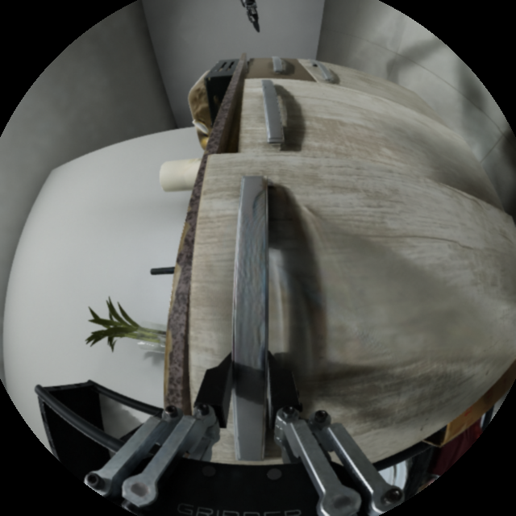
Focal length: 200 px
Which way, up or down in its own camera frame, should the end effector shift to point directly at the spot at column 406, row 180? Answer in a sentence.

For the jaws to point directly at the spot at column 406, row 180, the camera frame direction is up.

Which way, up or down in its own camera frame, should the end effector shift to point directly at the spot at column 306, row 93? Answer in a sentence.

For the jaws to point directly at the spot at column 306, row 93, the camera frame direction is up.

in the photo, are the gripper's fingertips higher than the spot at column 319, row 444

Yes.

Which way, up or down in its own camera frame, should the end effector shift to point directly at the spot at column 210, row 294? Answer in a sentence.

For the jaws to point directly at the spot at column 210, row 294, the camera frame direction is up.

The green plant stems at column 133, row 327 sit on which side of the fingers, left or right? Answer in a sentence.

To grasp the green plant stems at column 133, row 327, the jaws have to slide left.

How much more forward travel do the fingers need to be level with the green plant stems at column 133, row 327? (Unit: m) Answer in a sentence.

Moving straight along its axis, the tool tip reaches the level of the green plant stems at column 133, row 327 after 0.269 m.

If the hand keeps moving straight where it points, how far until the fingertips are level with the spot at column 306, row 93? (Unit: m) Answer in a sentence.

Projected onto the approach axis, the distance from the fingertips to the spot at column 306, row 93 comes to 0.199 m.

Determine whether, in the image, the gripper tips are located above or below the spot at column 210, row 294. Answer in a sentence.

The gripper tips appear below the spot at column 210, row 294 in the image.

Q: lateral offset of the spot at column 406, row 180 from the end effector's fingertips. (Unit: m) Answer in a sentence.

To line the gripper up with the spot at column 406, row 180, it needs to move 0.188 m right.

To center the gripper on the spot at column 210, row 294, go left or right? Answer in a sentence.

The spot at column 210, row 294 is positioned to the gripper's left.

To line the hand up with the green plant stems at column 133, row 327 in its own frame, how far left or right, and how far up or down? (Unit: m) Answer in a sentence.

To center the green plant stems at column 133, row 327 on the tool axis, the gripper moves 0.315 m left and 0.142 m down.

